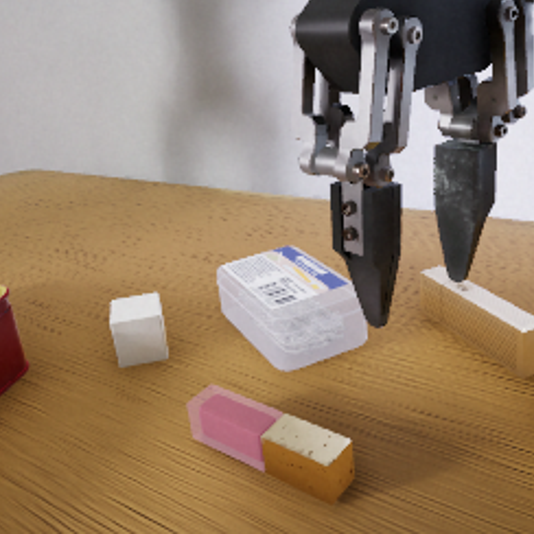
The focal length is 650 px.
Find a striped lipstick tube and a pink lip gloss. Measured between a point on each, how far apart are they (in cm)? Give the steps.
Striped lipstick tube: pixel (471, 303), depth ≈ 35.5 cm
Pink lip gloss: pixel (272, 451), depth ≈ 28.5 cm
Offset in the image plane ≈ 13.0 cm
Depth offset = 35.5 - 28.5 = 7.0 cm
Total distance = sqrt(offset in the image plane^2 + depth offset^2) = sqrt(13.0^2 + 7.0^2) = 14.8 cm
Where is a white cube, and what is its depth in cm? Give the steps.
Location: (136, 327)
Opposite edges: (132, 297), (144, 362)
Span in pixels = sqrt((144 - 132)^2 + (362 - 297)^2) = 66 px
True span ≈ 4.1 cm
Depth = focal length * true span / span in pixels = 650 * 4.1 / 66 = 40.4 cm
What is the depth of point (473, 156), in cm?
25.3
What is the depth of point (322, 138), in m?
0.223
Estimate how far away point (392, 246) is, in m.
0.234
